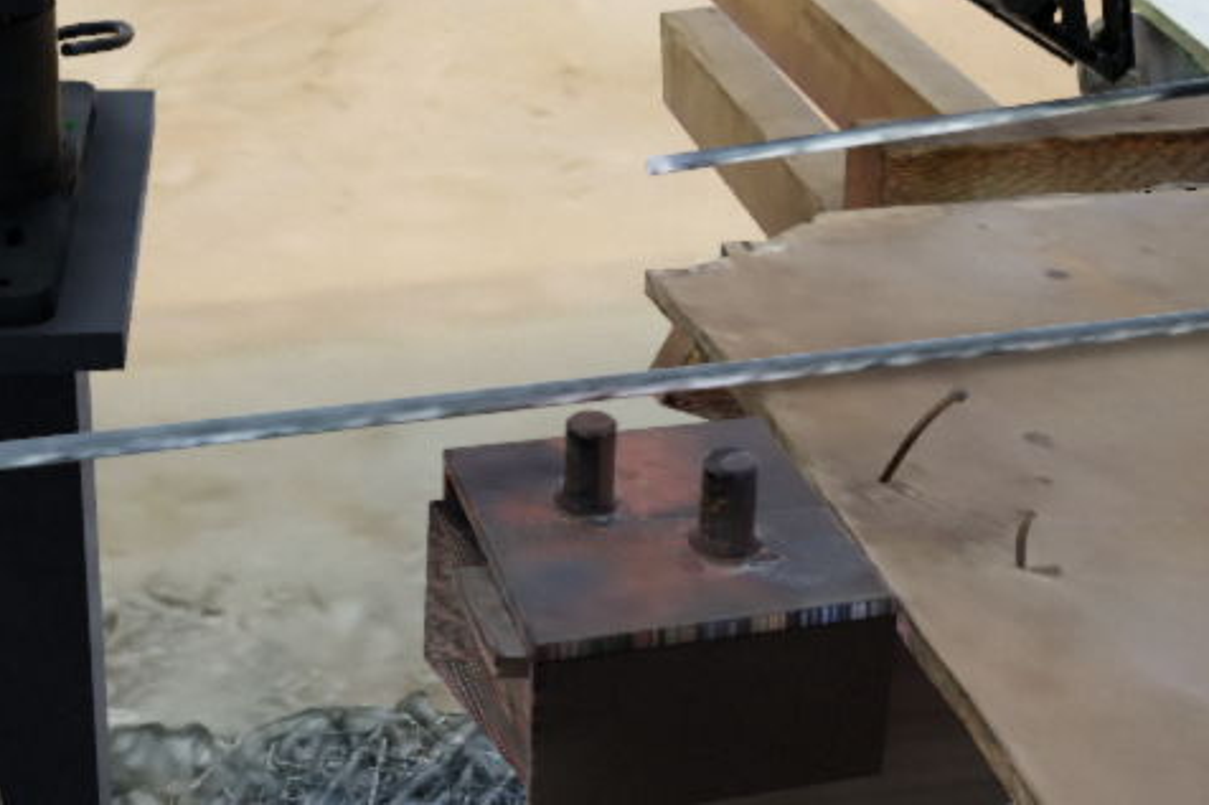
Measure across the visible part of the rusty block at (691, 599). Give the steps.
Physical size ≈ 9.0 cm
Endpoints: (518, 628), (875, 569)
Apparent size = √((875 - 518)² + (628 - 569)²) = 362 px
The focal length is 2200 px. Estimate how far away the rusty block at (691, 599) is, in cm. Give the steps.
Depth = focal length · physical size / apparent size = 2200 · 9.0 / 362 = 54.7 cm
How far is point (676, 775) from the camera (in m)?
0.52
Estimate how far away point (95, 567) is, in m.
0.79
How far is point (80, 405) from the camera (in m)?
0.74
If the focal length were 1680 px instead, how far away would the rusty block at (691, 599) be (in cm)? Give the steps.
Depth = focal length · physical size / apparent size = 1680 · 9.0 / 362 = 41.8 cm
